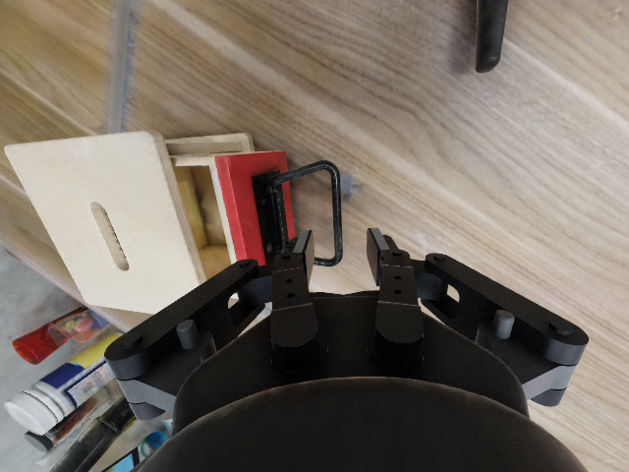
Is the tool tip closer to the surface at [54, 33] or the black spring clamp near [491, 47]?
black spring clamp near [491, 47]

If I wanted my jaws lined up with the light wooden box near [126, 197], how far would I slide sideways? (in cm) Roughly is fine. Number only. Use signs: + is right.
-15

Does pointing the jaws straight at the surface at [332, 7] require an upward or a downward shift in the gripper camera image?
up

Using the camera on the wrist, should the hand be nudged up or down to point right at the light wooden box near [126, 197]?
up

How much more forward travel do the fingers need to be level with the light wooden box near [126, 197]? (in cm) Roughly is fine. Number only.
3

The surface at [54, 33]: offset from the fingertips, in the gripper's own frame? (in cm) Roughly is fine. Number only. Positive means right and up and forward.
[-31, 17, 19]

